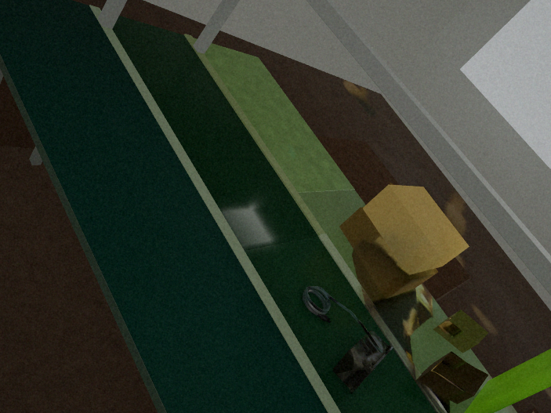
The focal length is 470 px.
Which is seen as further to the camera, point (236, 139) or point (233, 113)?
point (233, 113)

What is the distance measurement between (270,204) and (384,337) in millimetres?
590

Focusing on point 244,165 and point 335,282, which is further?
point 244,165

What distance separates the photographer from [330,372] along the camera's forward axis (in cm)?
127.9

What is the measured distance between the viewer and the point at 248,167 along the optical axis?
170.3 cm

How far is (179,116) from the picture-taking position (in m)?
1.645

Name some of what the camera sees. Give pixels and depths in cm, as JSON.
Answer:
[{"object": "housing", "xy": [353, 368], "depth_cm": 124.3}]

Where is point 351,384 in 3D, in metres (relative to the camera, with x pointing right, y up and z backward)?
(0.205, -0.480, -1.254)

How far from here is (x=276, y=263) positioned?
1.443 m

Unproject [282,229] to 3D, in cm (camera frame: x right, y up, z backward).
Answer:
(2.4, -7.7, -158.4)

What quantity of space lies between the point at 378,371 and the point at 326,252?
0.438m

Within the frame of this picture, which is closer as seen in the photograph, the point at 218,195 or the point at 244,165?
the point at 218,195

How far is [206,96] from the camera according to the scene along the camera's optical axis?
1852 mm

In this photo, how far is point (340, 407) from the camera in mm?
1220

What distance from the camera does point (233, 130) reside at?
180.9cm

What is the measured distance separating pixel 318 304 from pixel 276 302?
0.568 ft

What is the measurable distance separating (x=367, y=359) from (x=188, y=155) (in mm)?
829

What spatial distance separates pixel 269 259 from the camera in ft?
4.706
